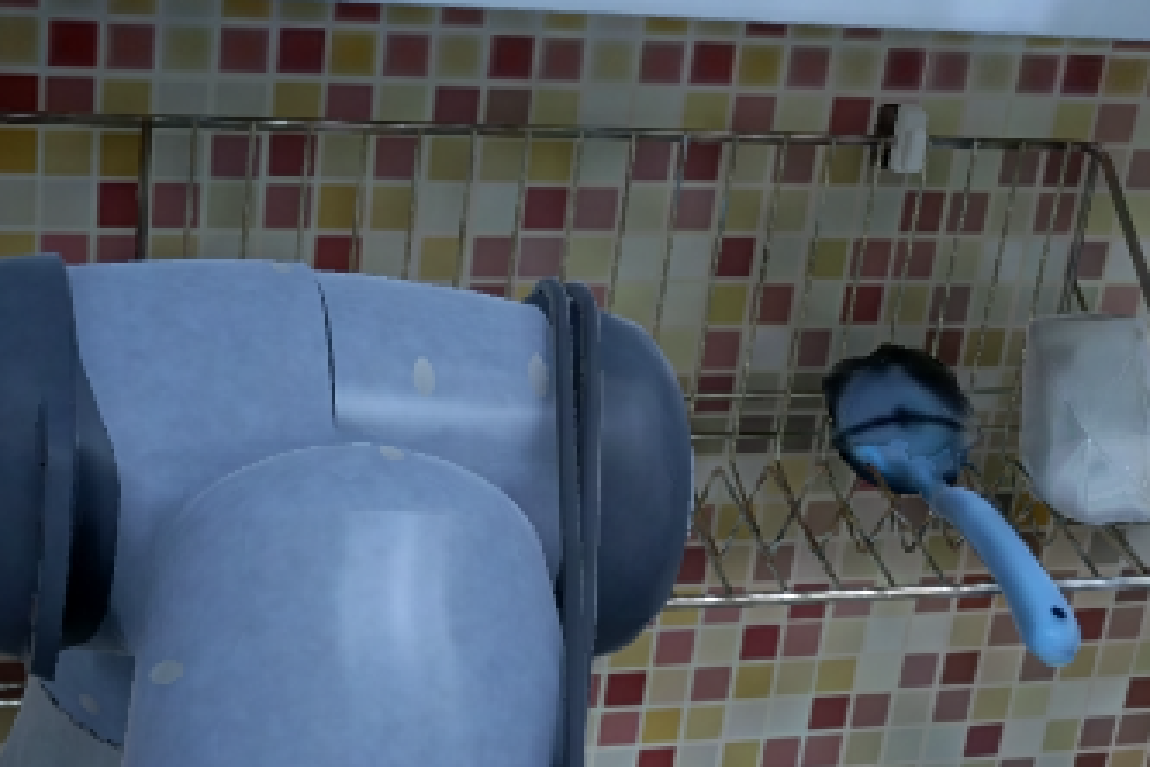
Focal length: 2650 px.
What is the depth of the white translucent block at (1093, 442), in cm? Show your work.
Actual size ~ 10.4 cm
Edge pixels: (1093, 310), (1093, 521)
Size in the image = 521 - 310 = 211 px
Depth = focal length * actual size / size in the image = 2650 * 10.4 / 211 = 130.6 cm
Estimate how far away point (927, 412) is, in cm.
128.5
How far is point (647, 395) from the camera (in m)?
0.708
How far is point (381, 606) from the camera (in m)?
0.585
